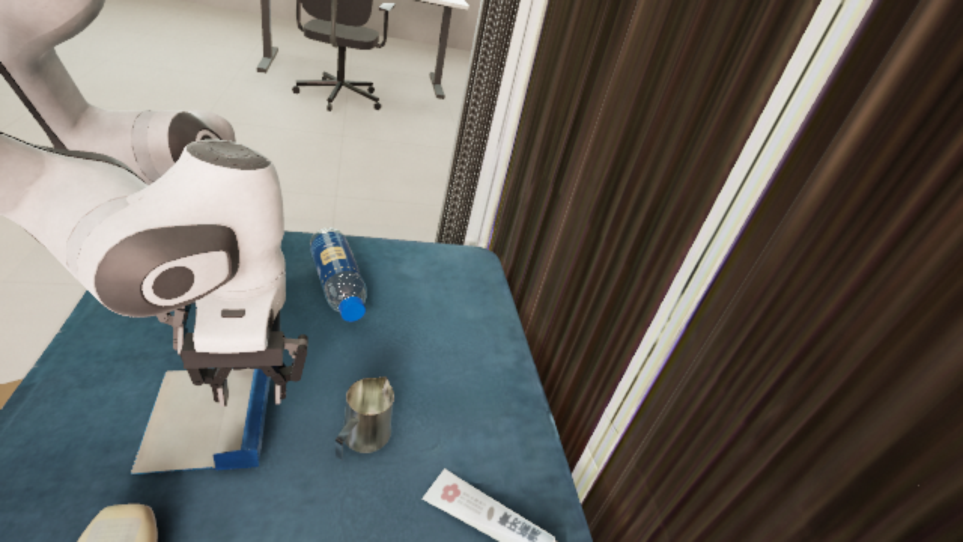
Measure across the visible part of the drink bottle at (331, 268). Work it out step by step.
Real size ≈ 6.5 cm
Edge pixels: (318, 273), (354, 261)
Size in the image = √((354 - 318)² + (273 - 261)²) = 38 px
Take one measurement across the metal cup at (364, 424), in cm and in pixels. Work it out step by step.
Real size ≈ 9.6 cm
Edge pixels: (362, 452), (368, 377)
Size in the image = √((368 - 362)² + (452 - 377)²) = 75 px
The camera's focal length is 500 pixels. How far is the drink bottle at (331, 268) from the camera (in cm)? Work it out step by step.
Depth = focal length · real size / size in the image = 500 · 6.5 / 38 = 85.5 cm
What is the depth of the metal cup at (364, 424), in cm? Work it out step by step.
Depth = focal length · real size / size in the image = 500 · 9.6 / 75 = 64.0 cm
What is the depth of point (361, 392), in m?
0.68
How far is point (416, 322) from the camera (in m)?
0.88
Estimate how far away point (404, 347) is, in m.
0.83
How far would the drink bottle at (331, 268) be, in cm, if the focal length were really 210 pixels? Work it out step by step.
Depth = focal length · real size / size in the image = 210 · 6.5 / 38 = 35.9 cm
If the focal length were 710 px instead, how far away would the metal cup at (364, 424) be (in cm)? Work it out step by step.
Depth = focal length · real size / size in the image = 710 · 9.6 / 75 = 90.9 cm
